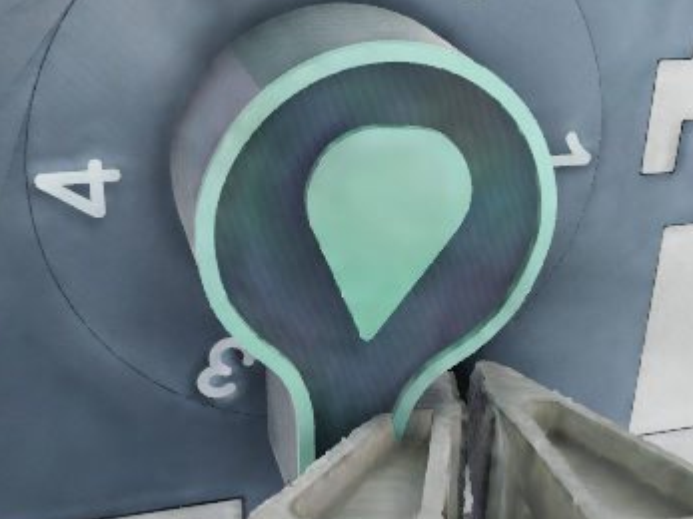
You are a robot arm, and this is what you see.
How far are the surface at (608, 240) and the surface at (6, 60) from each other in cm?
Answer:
8.4
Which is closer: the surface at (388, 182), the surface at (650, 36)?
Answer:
surface at (388, 182)
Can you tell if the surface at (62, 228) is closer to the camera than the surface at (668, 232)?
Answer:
Yes.
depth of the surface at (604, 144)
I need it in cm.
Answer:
13.9
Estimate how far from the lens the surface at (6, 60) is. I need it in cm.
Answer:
11.5
